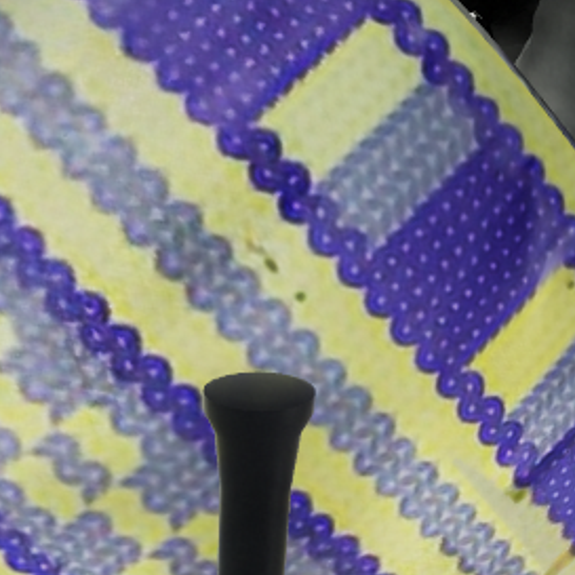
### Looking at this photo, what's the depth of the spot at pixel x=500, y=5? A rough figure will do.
Approx. 24 cm

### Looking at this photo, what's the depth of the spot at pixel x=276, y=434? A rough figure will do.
Approx. 9 cm

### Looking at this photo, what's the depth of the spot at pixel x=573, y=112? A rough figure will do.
Approx. 22 cm

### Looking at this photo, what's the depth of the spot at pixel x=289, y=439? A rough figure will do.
Approx. 9 cm

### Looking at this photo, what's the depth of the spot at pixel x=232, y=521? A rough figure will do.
Approx. 9 cm

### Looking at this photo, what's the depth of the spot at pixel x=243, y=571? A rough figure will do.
Approx. 9 cm

